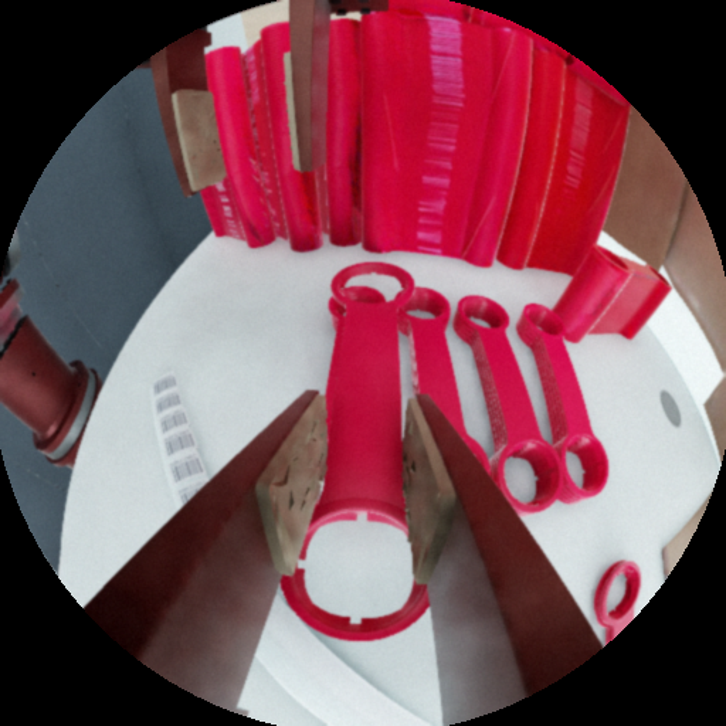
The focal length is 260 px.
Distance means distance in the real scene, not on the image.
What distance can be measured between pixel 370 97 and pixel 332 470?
258mm

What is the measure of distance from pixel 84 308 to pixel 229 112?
1425 mm

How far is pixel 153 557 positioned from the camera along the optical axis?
0.01 m

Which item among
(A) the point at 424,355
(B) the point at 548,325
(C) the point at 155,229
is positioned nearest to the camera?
(A) the point at 424,355

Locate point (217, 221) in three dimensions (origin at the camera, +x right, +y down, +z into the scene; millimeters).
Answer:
(-218, -212, 302)

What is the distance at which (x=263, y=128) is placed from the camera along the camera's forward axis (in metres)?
0.17

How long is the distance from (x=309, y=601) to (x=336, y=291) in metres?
0.11

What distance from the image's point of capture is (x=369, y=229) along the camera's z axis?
234 millimetres

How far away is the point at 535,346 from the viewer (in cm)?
15.8

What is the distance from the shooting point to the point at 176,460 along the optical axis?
4.42 inches

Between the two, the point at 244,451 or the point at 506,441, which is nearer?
the point at 244,451

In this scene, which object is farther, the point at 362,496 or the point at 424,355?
the point at 424,355

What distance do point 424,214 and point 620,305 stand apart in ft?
0.70

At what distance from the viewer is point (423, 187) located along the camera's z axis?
0.650 ft

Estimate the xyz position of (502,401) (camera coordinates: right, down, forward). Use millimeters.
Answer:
(73, 20, 119)

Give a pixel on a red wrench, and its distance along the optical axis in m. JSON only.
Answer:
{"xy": [348, 475], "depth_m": 0.062}

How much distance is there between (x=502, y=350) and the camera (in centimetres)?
14.1

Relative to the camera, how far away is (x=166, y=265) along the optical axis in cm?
131.4
